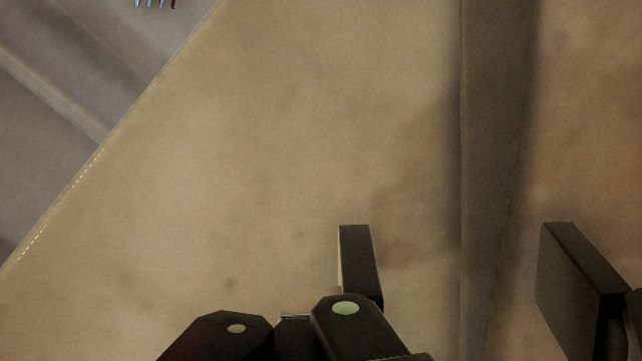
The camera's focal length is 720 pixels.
up or down in the cam view to aim at pixel 12,14 Answer: up
how far should the hand go to the side and up or down to be in front of pixel 275,50
(Unit: centimetres) Round it. Number only. Count left and down as positive. Answer: +4, -5
How distant is pixel 16,223 from the gripper fingertips (centimetres)? Round it. Number only. Answer: 26
Relative to the gripper, how far over to the left or right is pixel 12,14 (centimetres)? Round it. Number only. Positive means left. Answer: +16
Tell me how much farther the gripper must advance to line up with pixel 12,14. (Unit: centimetres) Round it. Number only. Answer: 15
